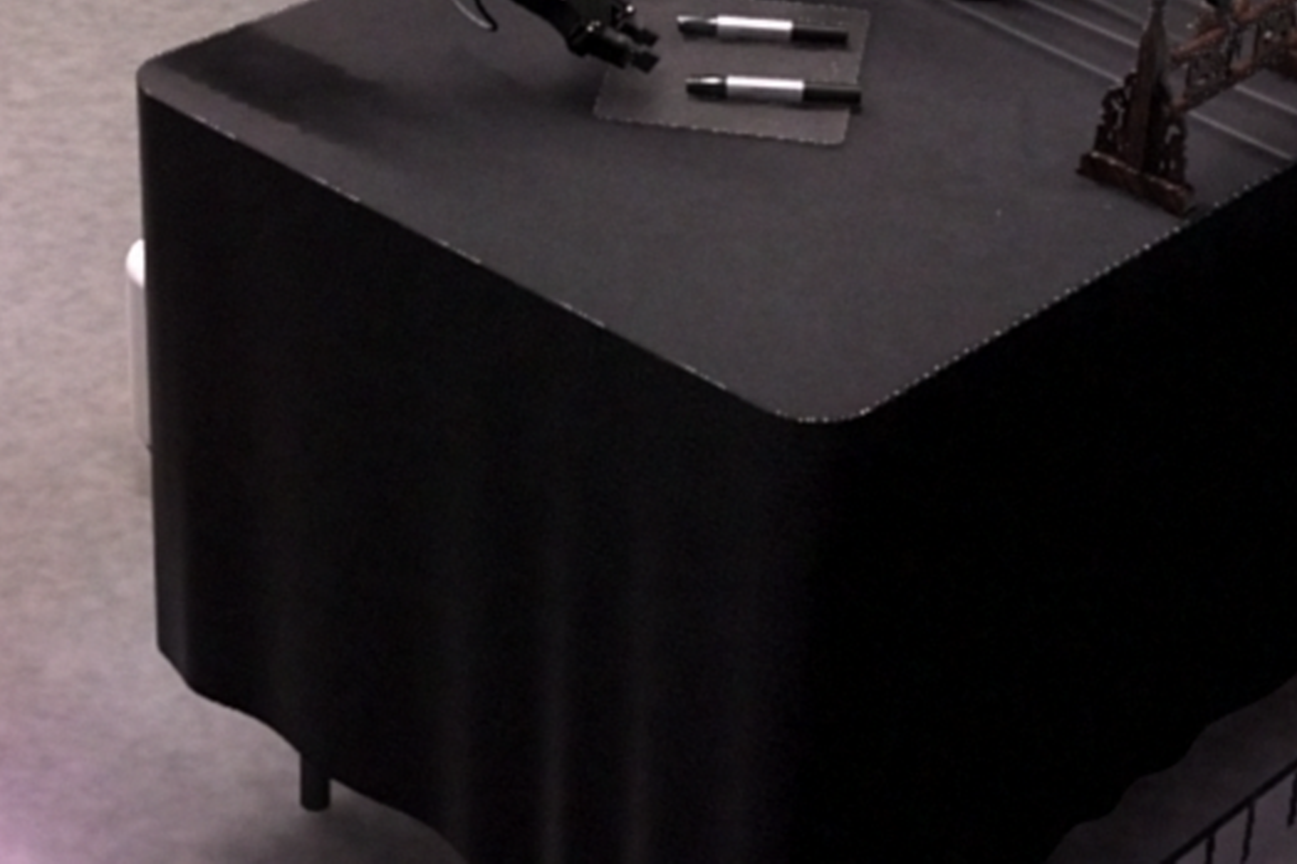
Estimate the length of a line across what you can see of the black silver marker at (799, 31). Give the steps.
Physical size ≈ 10.5 cm
Edges: (718, 26), (848, 35)
Apparent size = √((848 - 718)² + (35 - 26)²) = 130 px
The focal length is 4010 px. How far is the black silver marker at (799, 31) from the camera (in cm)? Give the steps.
Distance from the camera = focal length × physical size / apparent size = 4010 × 10.5 / 130 = 323.9 cm
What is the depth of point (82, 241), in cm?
435.9
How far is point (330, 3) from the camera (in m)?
3.246
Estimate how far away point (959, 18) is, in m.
3.288
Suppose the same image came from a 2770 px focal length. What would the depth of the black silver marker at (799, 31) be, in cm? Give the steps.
Distance from the camera = focal length × physical size / apparent size = 2770 × 10.5 / 130 = 223.7 cm
